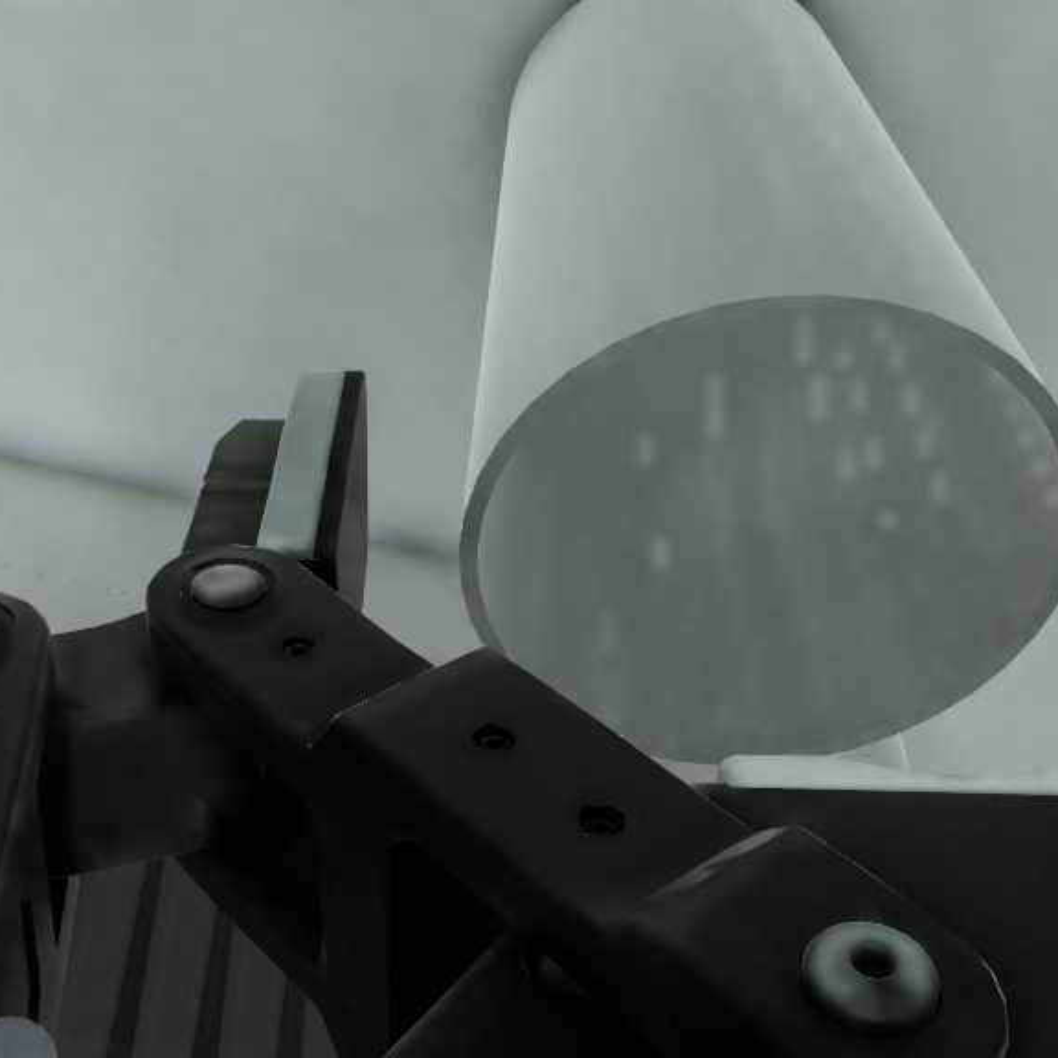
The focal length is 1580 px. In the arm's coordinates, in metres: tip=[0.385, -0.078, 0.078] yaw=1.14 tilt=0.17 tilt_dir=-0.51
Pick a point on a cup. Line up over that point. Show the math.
Cup: pixel (796, 518)
Going straight down, the gripper lands at: (682, 84)
Offset right in the image ≈ 0.014 m
Offset up in the image ≈ -0.034 m
Image right, in the arm's axes = (cos(yaw), sin(yaw)) = (cos(1.14), sin(1.14)) = (0.418, 0.909)
Image up, in the arm's axes = (-sin(yaw), cos(yaw)) = (-0.909, 0.418)
Move = offset right * image right + offset up * image up = 0.014 * (0.418, 0.909) + (-0.034) * (-0.909, 0.418) = (0.037, -0.001) m
Goal = tip + move = (0.385, -0.078) + (0.037, -0.001) = (0.422, -0.079) m
Length of the move = sqrt(0.037^2 + (-0.001)^2) = 0.037 m
Already lined up (within 0.02 m)? 0.037 >= 0.02, so no
